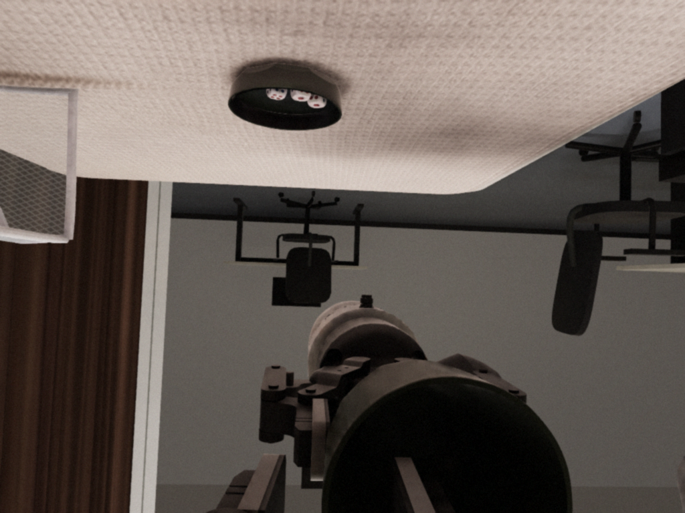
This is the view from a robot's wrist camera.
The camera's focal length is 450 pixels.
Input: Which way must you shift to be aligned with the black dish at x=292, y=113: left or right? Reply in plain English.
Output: The answer is left.
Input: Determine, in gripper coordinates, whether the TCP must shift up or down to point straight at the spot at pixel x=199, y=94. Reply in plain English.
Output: In the tool frame, the vertical direction toward the spot at pixel x=199, y=94 is up.
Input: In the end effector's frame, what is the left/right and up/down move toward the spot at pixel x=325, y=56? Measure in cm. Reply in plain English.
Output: In the gripper's own frame, pointing the fingers straight at the spot at pixel x=325, y=56 calls for a shift of 0.8 centimetres to the left and 20.5 centimetres up.
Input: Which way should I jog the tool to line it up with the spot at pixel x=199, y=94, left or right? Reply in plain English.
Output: Left!
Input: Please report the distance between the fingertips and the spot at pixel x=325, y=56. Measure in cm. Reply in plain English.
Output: Estimated at 24.9 centimetres.
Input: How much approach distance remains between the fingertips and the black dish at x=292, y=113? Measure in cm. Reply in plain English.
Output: Something like 22.1 centimetres.
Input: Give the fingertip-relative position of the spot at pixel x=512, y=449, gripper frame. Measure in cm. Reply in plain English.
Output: Move 6.4 centimetres to the right, 0.3 centimetres up and 2.8 centimetres forward.
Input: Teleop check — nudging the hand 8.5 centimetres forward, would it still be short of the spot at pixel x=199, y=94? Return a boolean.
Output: True
